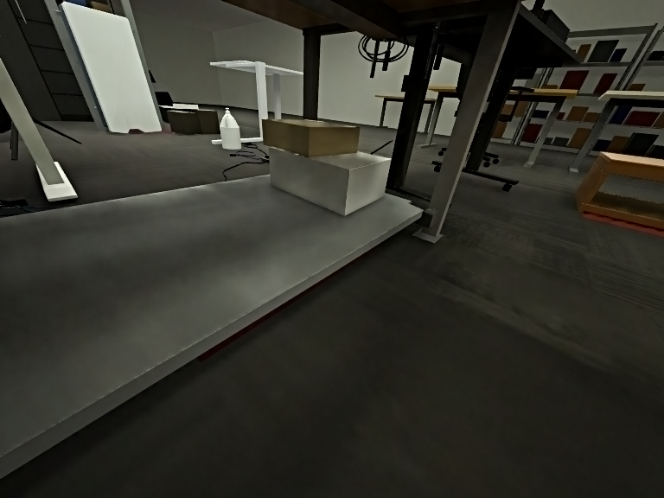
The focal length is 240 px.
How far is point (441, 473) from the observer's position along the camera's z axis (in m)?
0.328

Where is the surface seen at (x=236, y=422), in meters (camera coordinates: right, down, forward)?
(-0.146, 0.266, 0.361)

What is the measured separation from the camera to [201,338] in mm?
338

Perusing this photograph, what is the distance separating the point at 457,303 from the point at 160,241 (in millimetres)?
756

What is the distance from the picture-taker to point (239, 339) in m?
0.485

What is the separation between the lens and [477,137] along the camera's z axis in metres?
1.677

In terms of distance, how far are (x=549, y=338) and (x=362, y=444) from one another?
1.680ft

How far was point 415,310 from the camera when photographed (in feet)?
1.949

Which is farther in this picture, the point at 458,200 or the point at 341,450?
the point at 458,200

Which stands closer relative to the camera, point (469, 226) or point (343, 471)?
point (343, 471)

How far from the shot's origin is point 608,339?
56.3 centimetres

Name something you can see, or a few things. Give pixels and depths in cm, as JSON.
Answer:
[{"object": "white box", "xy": [361, 185], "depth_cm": 77.1}, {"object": "white jug", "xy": [228, 138], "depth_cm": 214.4}, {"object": "brown box", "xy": [284, 131], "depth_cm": 83.3}]

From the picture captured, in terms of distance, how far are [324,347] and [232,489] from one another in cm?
23.9

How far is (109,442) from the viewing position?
329 mm

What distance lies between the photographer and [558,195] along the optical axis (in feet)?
5.535

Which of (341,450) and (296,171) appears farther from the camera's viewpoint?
(296,171)

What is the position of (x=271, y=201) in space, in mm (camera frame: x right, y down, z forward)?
(-207, -163, 813)

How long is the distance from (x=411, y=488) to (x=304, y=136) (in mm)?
842
